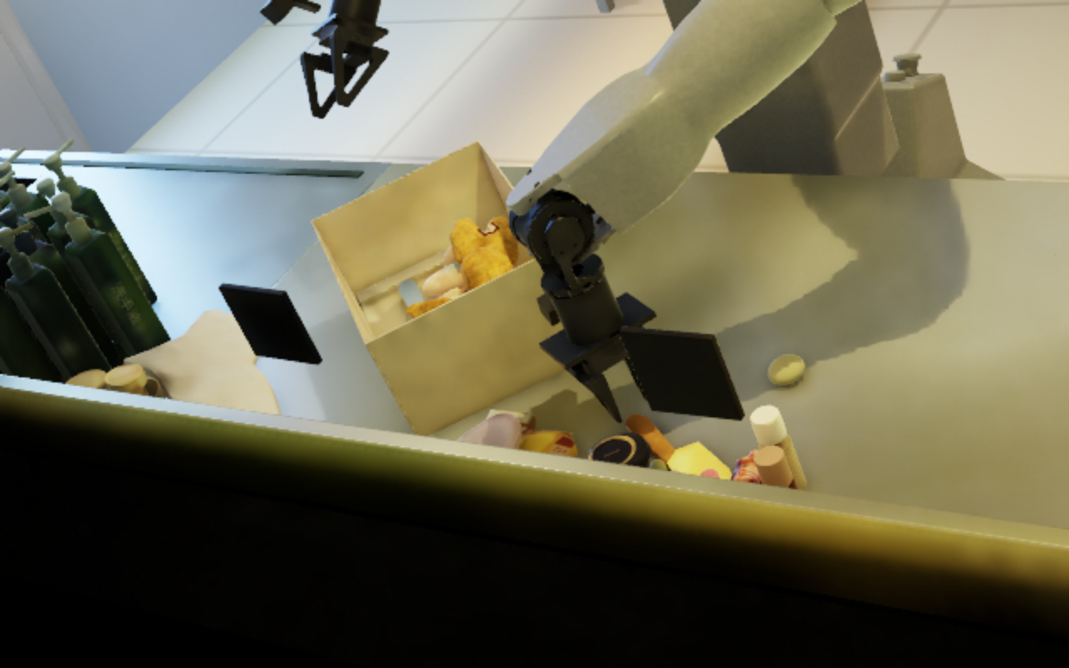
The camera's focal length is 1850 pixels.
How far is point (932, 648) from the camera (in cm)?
186.1
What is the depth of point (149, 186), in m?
2.705
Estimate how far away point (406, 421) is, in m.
1.999
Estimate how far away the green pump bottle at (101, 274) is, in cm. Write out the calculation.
True span ~ 5.9 cm
Endpoints: (85, 286), (123, 258)
Span in the image = sqrt((123 - 85)**2 + (286 - 258)**2) = 47 px
Distance = focal length * true span / span in the image = 1850 * 5.9 / 47 = 232.2 cm
